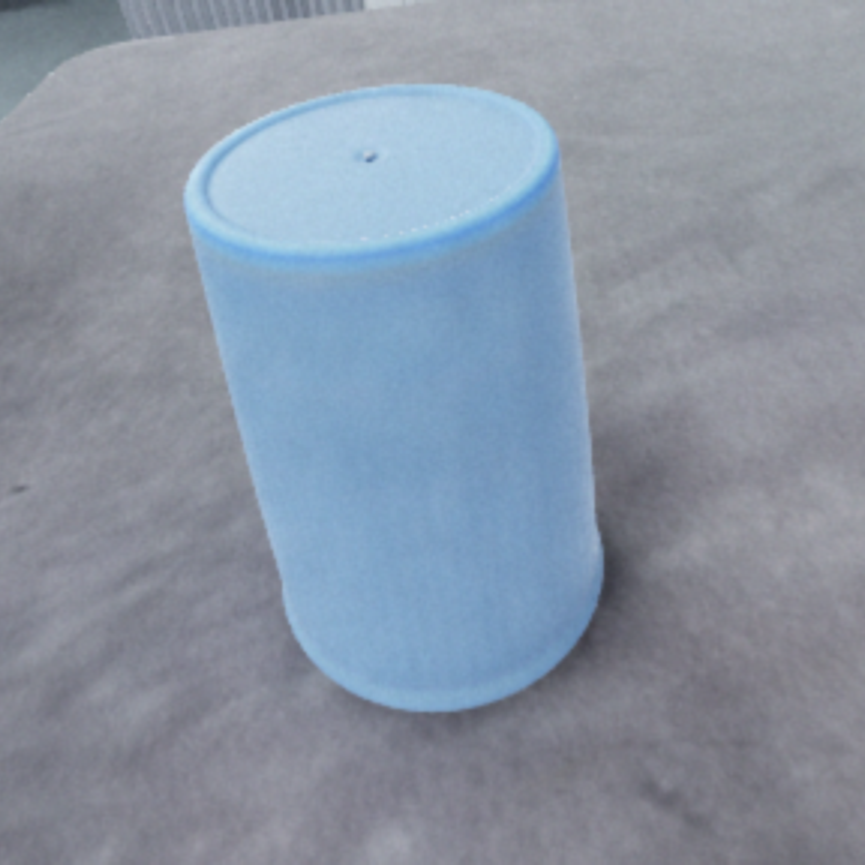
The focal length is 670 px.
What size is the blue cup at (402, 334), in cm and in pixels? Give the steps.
Physical size ≈ 12.3 cm
Opposite edges: (354, 90), (477, 705)
Size in the image = √((477 − 354)² + (705 − 90)²) = 627 px
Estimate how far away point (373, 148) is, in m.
0.102
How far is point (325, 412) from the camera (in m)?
0.097
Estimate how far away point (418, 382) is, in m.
0.093
